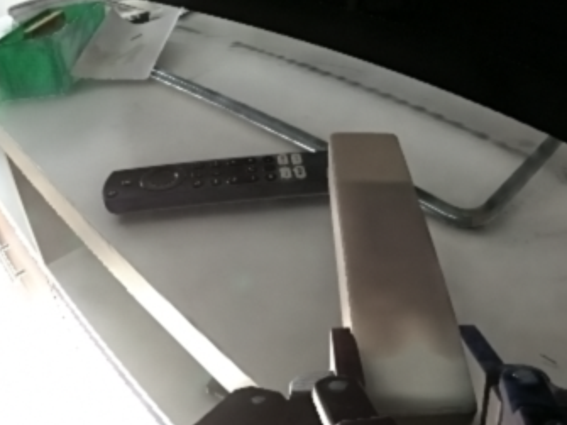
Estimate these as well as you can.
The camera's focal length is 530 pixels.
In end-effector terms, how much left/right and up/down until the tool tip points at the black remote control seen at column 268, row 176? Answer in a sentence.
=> For a straight-on approach to the black remote control, shift the end effector 5.6 cm left and 4.1 cm up.
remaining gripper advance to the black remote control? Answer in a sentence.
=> In the gripper's forward direction, the gap from the tips to the black remote control measures 16.3 cm.
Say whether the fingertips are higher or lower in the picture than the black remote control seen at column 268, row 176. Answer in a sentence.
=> The fingertips are lower in the picture.
